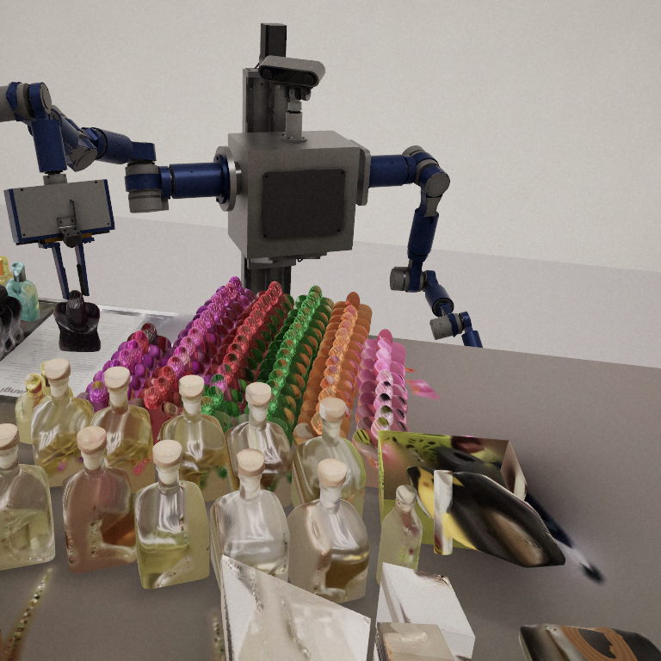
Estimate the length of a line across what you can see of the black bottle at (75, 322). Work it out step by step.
Real span ≈ 6.9 cm
Endpoints: (56, 323), (98, 322)
Apparent span = sqrt((98 - 56)^2 + (323 - 322)^2) = 42 px
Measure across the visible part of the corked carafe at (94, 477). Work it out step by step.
Real span ≈ 17.6 cm
Endpoints: (91, 426), (102, 568)
Apparent span = sqrt((102 - 91)^2 + (568 - 426)^2) = 142 px
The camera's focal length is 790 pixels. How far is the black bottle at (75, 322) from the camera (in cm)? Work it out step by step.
Distance from the camera = focal length * real span / apparent span = 790 * 6.9 / 42 = 129.8 cm
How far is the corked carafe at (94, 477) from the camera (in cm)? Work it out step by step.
Distance from the camera = focal length * real span / apparent span = 790 * 17.6 / 142 = 97.9 cm
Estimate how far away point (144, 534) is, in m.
0.88
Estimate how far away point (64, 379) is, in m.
1.04
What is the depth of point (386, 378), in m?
1.19
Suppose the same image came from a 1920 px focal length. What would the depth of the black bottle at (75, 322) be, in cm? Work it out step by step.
Distance from the camera = focal length * real span / apparent span = 1920 * 6.9 / 42 = 315.4 cm
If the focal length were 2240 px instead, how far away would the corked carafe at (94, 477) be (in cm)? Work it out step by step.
Distance from the camera = focal length * real span / apparent span = 2240 * 17.6 / 142 = 277.6 cm
